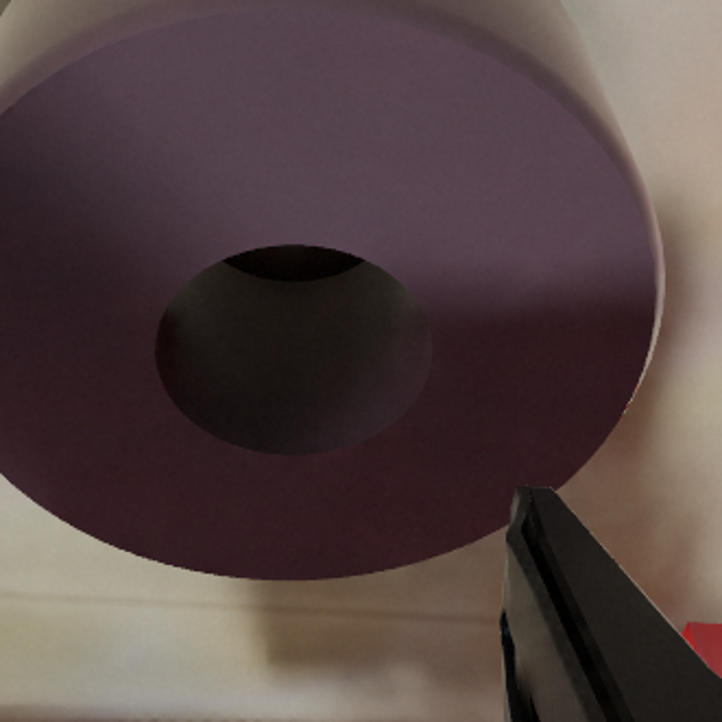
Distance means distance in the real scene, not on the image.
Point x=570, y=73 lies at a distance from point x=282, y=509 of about 8.3 cm.
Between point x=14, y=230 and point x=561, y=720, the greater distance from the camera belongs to point x=14, y=230.
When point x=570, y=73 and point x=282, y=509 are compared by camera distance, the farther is point x=282, y=509.
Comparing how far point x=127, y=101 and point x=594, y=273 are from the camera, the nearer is point x=127, y=101.
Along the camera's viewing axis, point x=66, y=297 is 15.2 cm out.
